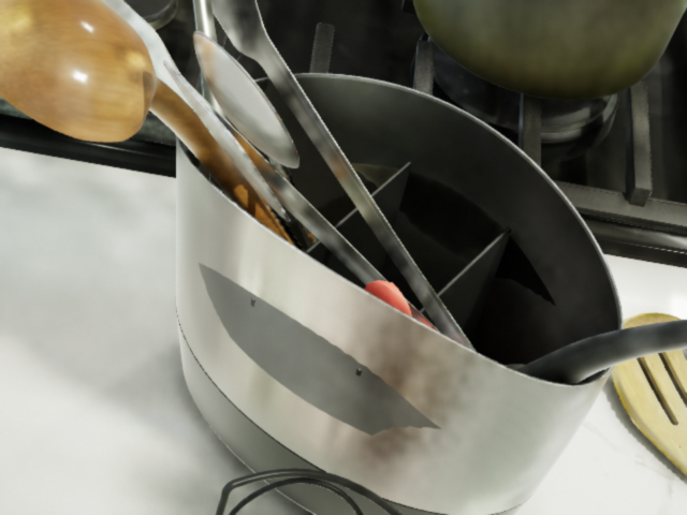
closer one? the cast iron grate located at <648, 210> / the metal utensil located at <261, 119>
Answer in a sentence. The metal utensil is nearer the lens.
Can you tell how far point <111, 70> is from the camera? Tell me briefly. Estimated at 632 millimeters.
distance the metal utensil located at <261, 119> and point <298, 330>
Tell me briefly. About 96 millimeters.
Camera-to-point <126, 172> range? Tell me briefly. Approximately 914 millimeters.
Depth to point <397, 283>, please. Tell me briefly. Depth: 828 millimeters.
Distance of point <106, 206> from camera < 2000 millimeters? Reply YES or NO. YES
